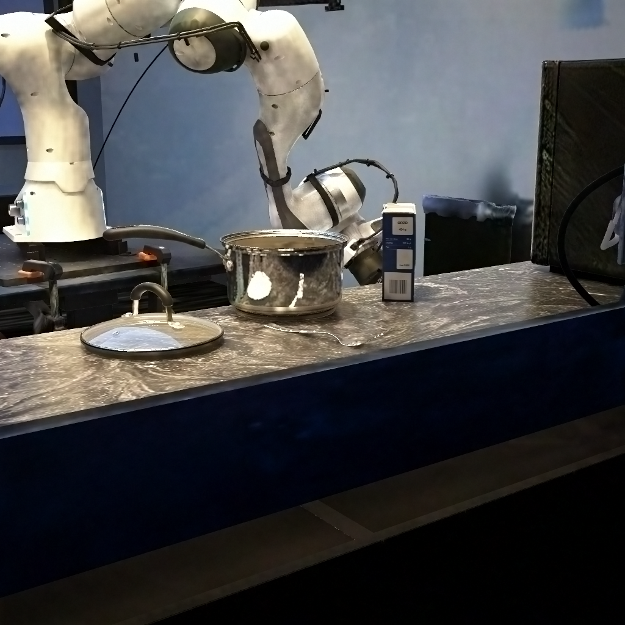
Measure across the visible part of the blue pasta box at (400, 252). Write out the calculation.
Physical span: about 4.7 cm
Edge pixels: (382, 252), (415, 252)
Apparent span = 415 - 382 = 33 px
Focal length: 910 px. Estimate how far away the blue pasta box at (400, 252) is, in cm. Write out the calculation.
Depth = focal length * physical span / apparent span = 910 * 4.7 / 33 = 129.6 cm
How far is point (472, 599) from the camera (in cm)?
75.3
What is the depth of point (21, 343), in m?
1.078
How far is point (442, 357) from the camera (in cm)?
70.5
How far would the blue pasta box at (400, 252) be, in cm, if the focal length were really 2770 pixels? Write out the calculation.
Depth = focal length * physical span / apparent span = 2770 * 4.7 / 33 = 394.5 cm
